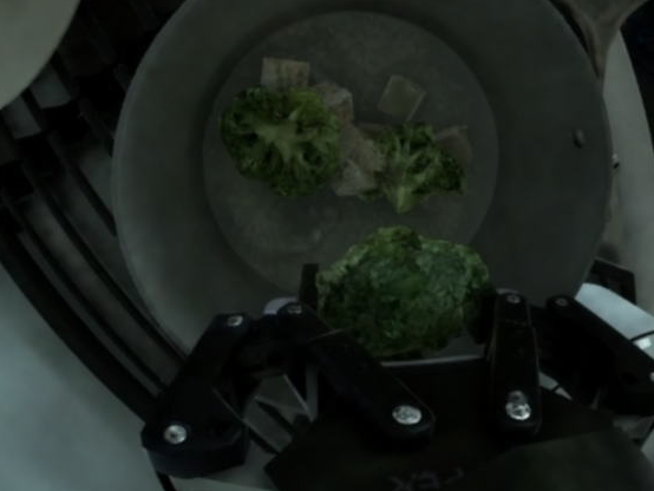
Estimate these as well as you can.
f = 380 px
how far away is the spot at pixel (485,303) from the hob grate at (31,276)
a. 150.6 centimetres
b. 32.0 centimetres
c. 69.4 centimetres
b
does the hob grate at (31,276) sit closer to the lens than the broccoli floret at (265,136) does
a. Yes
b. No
b
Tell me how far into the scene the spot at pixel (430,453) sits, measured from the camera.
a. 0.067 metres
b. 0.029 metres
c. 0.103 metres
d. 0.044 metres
a
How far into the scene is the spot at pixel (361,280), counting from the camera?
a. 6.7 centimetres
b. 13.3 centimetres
b
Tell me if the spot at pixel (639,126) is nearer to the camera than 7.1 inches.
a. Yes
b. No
b
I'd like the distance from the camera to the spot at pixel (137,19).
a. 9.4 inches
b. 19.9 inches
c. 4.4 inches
a
